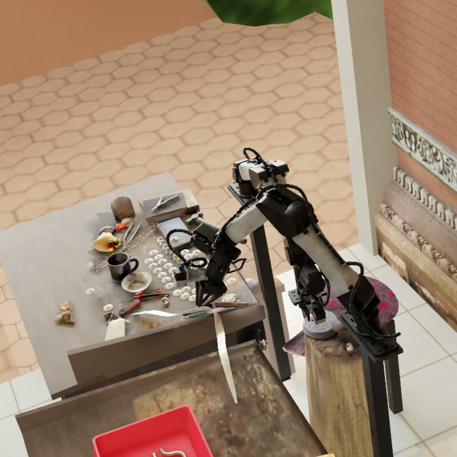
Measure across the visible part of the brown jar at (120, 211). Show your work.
Physical size: about 7.1 cm
Edges: (113, 214), (133, 207)
Size in pixels = sqrt((133 - 113)^2 + (214 - 207)^2) = 21 px
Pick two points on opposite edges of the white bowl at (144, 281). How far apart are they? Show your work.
Physical size: about 8.8 cm
Edges: (122, 281), (150, 281)
Size in pixels = 150 - 122 = 28 px
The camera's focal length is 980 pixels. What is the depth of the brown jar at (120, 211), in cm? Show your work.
Depth = focal length * physical size / size in pixels = 980 * 7.1 / 21 = 331.3 cm
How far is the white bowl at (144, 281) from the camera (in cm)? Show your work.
Depth = focal length * physical size / size in pixels = 980 * 8.8 / 28 = 308.0 cm
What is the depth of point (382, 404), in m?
2.70
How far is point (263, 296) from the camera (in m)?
3.45
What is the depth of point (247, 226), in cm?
257.2
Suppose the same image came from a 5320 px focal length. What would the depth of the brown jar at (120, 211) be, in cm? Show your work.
Depth = focal length * physical size / size in pixels = 5320 * 7.1 / 21 = 1798.7 cm
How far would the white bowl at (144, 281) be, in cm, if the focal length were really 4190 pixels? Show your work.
Depth = focal length * physical size / size in pixels = 4190 * 8.8 / 28 = 1316.9 cm
